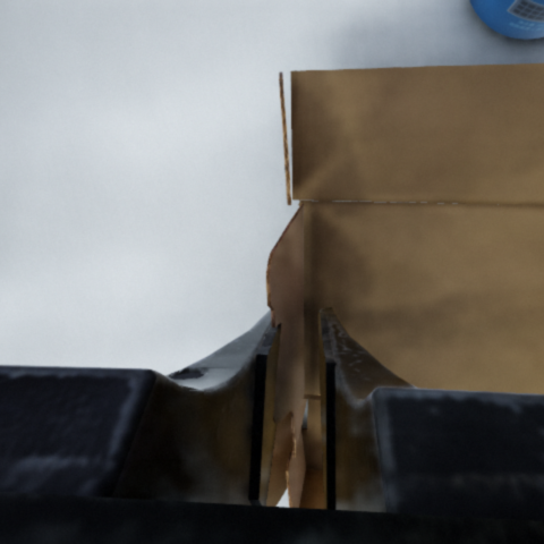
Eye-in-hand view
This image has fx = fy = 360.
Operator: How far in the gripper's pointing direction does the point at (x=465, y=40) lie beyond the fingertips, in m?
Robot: 0.117 m.
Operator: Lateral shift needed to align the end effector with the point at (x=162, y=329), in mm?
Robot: Left 94 mm.
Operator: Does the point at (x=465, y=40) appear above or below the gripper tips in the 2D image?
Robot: Above.
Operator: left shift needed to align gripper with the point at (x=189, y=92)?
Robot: Yes.
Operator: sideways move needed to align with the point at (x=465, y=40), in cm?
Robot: Right 7.3 cm.
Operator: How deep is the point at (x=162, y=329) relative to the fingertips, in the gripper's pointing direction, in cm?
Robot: 3.0 cm.
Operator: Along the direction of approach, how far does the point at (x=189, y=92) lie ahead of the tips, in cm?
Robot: 11.3 cm.
